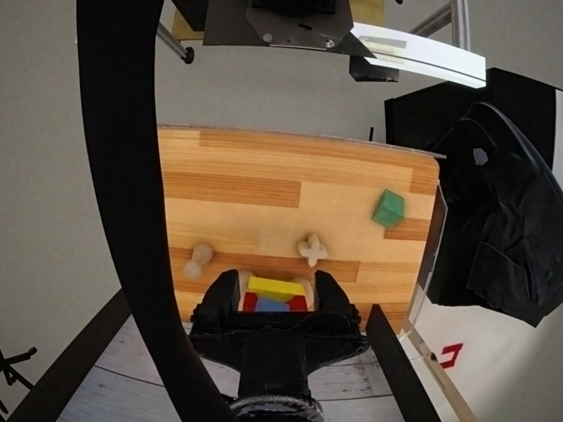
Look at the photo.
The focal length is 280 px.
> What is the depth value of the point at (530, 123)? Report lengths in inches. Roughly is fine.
14in.
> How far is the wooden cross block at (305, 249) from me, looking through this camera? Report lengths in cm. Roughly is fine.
31cm.
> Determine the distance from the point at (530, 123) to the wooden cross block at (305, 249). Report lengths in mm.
466mm.
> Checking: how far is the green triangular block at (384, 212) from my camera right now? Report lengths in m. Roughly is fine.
0.31m.
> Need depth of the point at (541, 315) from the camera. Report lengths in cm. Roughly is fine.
40cm.
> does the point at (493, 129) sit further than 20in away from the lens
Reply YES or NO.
NO.
